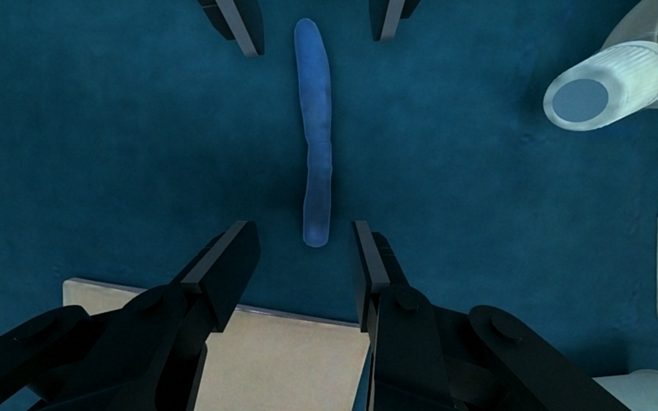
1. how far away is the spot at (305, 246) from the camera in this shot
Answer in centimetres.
12.9 cm
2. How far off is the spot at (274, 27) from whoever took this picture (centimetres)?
10.7 cm
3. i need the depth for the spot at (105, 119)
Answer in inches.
4.6 in
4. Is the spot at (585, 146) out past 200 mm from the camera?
No
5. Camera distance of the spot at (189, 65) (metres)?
0.111 m
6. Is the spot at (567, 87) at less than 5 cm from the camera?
No
